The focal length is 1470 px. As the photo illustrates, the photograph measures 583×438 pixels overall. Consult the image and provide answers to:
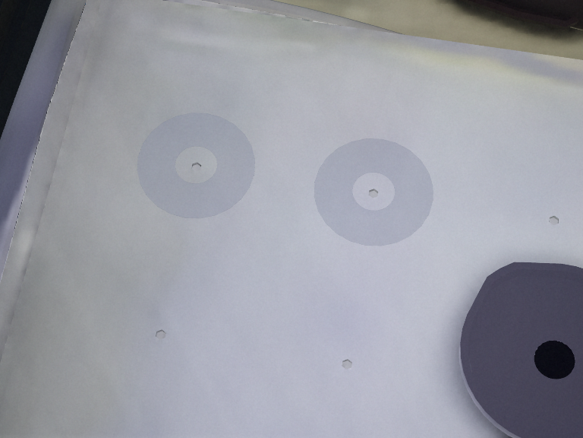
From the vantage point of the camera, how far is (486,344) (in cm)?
31.3

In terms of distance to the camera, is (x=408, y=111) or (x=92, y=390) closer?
(x=92, y=390)

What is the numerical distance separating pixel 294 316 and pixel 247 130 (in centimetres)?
4.7

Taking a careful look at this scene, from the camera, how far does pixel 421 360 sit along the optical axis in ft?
1.041

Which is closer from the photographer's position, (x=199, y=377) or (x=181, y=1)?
(x=199, y=377)

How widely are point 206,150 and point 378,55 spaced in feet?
0.155

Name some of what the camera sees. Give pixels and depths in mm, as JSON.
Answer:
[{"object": "white panel", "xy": [202, 199], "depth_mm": 332}]

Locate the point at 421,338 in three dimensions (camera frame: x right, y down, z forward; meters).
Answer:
(0.028, 0.026, 0.319)

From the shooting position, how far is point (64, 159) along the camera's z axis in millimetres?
337

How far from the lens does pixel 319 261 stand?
1.072ft

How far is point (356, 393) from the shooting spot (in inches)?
12.36

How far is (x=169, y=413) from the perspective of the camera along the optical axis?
31.2 cm

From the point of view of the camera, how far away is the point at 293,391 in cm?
31.4

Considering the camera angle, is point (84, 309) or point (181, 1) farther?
point (181, 1)

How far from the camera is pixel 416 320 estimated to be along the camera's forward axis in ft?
1.054

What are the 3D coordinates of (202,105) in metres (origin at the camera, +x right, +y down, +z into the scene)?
(-0.021, -0.026, 0.343)

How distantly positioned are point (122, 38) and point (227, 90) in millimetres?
29

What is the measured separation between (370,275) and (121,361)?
0.058m
